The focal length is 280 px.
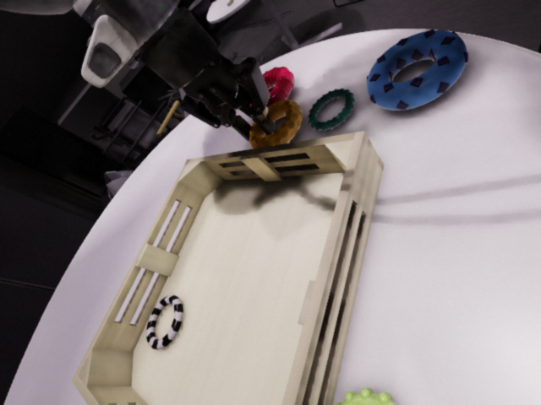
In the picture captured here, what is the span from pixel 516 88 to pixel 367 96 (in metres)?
0.143

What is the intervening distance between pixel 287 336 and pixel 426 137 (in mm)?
221

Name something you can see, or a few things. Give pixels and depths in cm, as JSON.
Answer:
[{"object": "thin green ring", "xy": [351, 102], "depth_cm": 32.5}, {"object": "wooden tray", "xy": [294, 202], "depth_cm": 31.3}, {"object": "blue thick ring", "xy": [428, 85], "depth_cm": 24.8}]

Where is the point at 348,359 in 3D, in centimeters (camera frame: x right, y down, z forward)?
(5.9, 11.9, 20.5)

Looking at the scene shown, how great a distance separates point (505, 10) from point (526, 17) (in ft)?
0.481

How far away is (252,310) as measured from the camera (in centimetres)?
27.8

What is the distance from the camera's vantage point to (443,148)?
236 millimetres

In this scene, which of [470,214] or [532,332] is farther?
[470,214]

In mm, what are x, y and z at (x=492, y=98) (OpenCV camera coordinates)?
(194, -91, 230)

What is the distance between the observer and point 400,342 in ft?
0.621

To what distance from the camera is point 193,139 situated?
0.578 m

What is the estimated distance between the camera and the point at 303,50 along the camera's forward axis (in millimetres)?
478

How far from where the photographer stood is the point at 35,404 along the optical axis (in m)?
0.456

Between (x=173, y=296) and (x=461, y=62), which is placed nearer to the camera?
(x=461, y=62)

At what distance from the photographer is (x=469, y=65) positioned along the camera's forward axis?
0.260 metres

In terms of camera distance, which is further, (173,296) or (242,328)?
(173,296)

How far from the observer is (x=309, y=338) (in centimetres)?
17.7

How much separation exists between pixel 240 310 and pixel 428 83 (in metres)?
0.286
